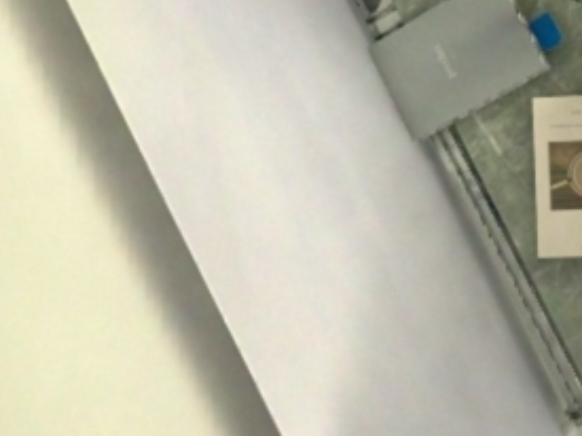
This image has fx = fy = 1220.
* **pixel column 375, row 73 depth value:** 1.72 metres.
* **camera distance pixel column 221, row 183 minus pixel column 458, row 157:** -0.71 metres.
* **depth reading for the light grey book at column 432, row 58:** 1.69 metres.
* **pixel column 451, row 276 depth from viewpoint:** 1.56 metres.
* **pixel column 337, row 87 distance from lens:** 1.50 metres.
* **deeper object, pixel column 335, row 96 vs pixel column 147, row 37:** Pixel column 335, row 96.
